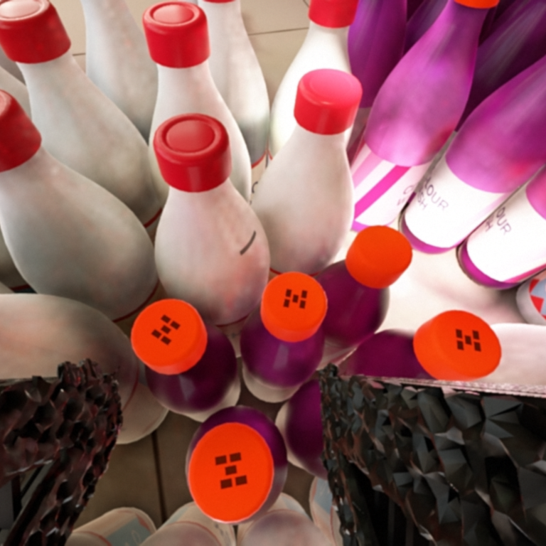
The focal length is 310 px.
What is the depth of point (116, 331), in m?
0.166
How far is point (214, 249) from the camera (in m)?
0.145
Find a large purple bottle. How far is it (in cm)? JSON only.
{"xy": [429, 97], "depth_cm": 22.2}
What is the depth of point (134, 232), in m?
0.172
